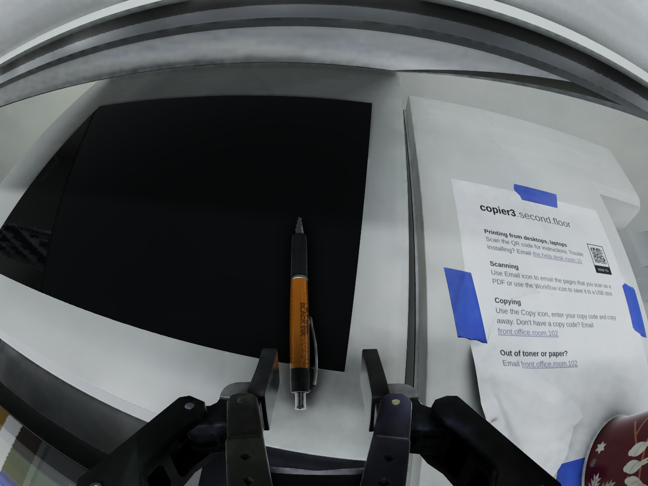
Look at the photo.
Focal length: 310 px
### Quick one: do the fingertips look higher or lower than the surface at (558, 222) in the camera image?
lower

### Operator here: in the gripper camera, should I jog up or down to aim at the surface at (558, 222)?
up

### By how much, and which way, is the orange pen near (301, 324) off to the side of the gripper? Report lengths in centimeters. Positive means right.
-1.2

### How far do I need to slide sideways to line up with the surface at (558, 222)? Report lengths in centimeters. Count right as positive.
25.5

